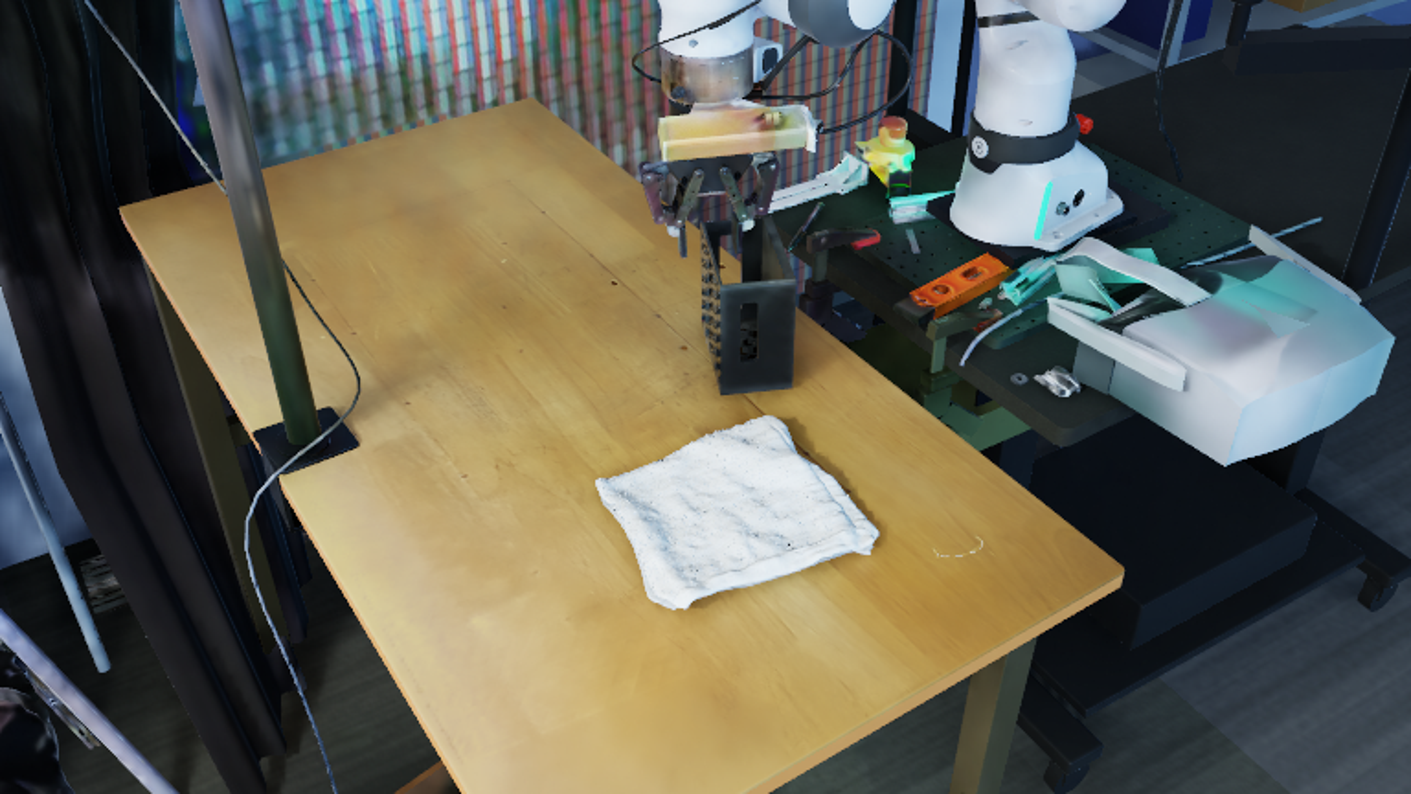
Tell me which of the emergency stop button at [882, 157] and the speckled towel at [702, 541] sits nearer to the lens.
speckled towel

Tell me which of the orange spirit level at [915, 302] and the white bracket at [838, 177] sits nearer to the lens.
orange spirit level

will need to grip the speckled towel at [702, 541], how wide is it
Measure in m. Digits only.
0.2

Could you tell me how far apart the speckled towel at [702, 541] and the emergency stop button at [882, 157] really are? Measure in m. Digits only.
0.8

